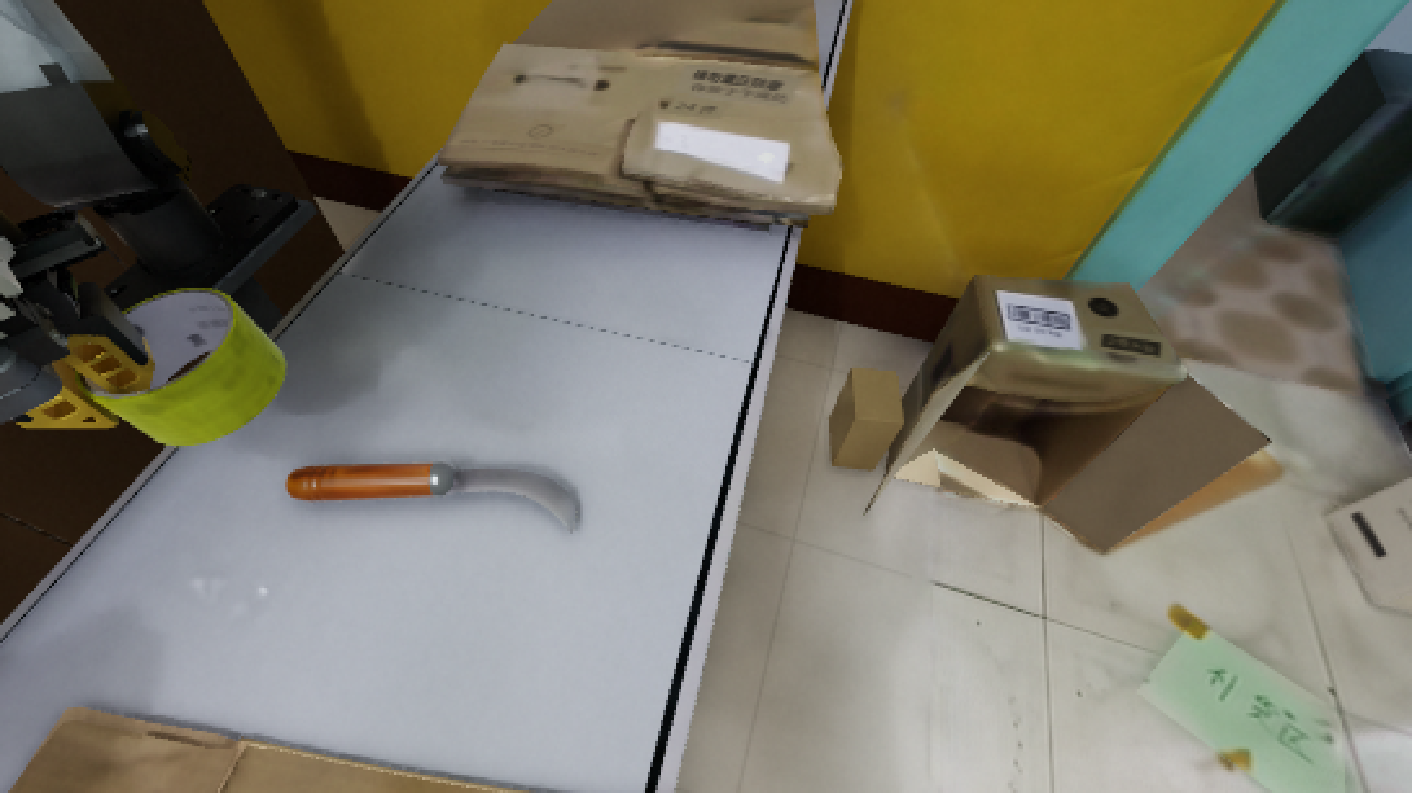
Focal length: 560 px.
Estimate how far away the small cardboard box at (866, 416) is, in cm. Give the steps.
Actual size ≈ 23.3 cm
Edge pixels: (866, 367), (866, 469)
Apparent size = 469 - 367 = 102 px
Distance from the camera = focal length * actual size / apparent size = 560 * 23.3 / 102 = 127.9 cm
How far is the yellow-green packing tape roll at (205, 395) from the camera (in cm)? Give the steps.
Actual size ≈ 8.6 cm
Edge pixels: (139, 430), (237, 304)
Apparent size = sqrt((237 - 139)^2 + (430 - 304)^2) = 160 px
Distance from the camera = focal length * actual size / apparent size = 560 * 8.6 / 160 = 30.1 cm
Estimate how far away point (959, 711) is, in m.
1.010
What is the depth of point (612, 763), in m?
0.290
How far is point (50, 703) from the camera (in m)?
0.304
